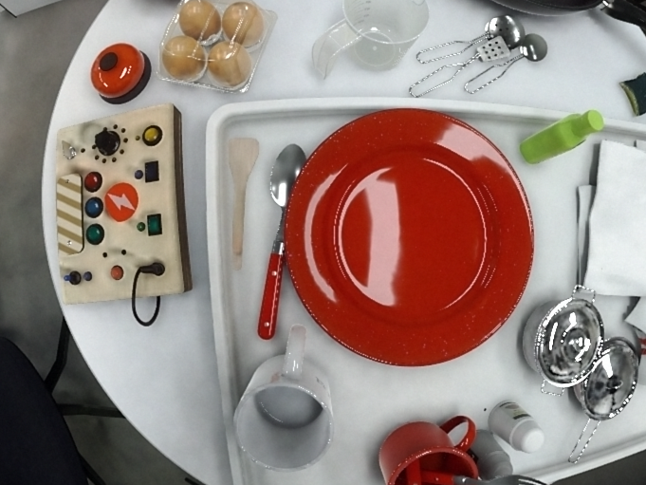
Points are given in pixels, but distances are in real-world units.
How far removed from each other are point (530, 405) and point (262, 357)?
1.030 ft

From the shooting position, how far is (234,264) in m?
0.39

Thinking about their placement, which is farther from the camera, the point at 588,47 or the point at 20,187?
the point at 20,187

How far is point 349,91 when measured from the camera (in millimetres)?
409

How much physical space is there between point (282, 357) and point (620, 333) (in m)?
0.42

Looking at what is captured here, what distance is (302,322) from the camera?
0.39 m

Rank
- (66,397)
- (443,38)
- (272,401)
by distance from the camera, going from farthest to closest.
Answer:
(66,397)
(443,38)
(272,401)

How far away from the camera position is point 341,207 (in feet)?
1.30

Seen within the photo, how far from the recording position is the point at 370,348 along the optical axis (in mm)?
372

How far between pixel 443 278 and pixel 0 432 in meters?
0.97

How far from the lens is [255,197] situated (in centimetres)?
39.7

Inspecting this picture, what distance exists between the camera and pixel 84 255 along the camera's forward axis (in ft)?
1.20

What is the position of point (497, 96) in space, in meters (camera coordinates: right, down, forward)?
(0.200, -0.173, 0.413)

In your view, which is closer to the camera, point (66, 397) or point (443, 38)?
point (443, 38)

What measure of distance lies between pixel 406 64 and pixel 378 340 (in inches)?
11.80

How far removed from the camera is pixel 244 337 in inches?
15.43

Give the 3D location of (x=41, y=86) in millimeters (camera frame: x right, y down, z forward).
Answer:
(-1021, -580, 1130)
